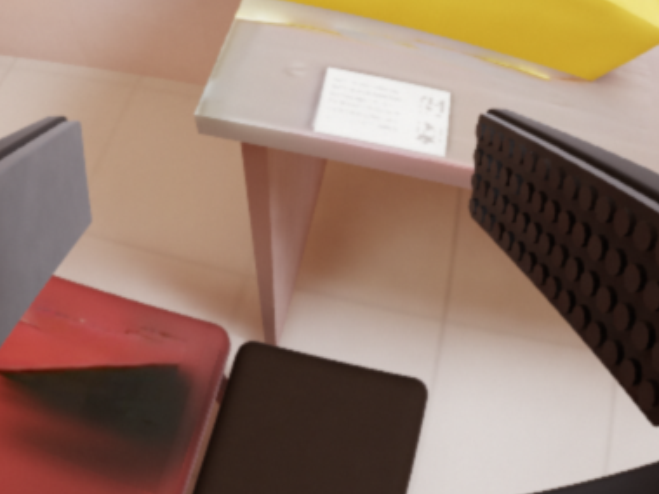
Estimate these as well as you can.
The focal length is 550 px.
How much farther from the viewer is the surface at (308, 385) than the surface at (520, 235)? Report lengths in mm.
Just about 473 mm.
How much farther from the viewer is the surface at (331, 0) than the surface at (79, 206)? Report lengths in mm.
Just about 269 mm.
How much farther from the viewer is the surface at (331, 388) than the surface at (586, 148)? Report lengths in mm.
Just about 486 mm.
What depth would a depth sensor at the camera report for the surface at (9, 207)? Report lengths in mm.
The camera is 61 mm from the surface at (9, 207).
